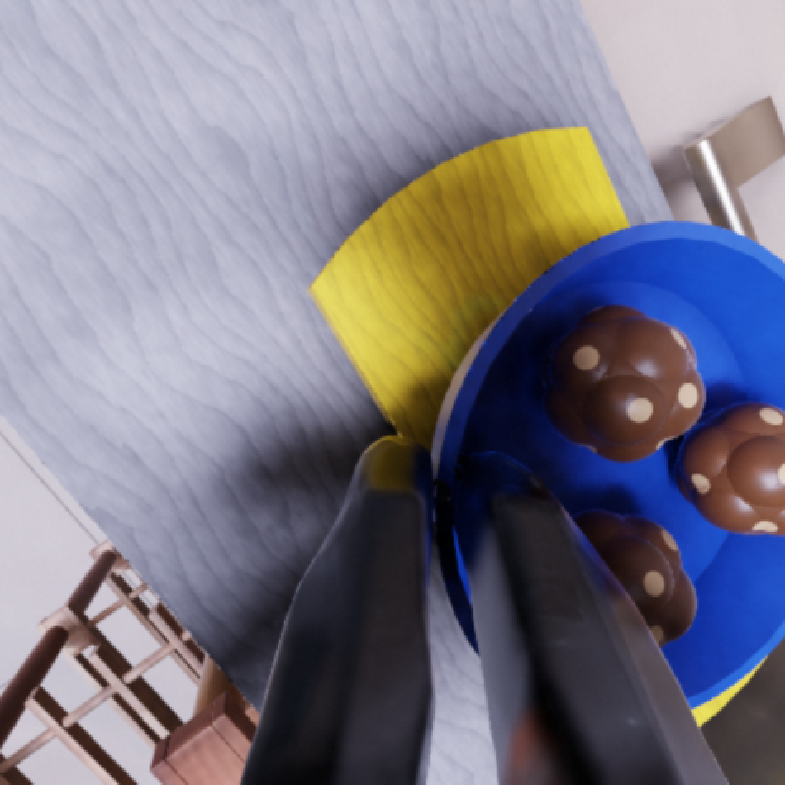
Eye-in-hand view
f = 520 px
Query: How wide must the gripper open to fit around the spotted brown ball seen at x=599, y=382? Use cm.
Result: roughly 3.0 cm
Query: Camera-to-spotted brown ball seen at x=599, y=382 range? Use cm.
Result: roughly 9.4 cm
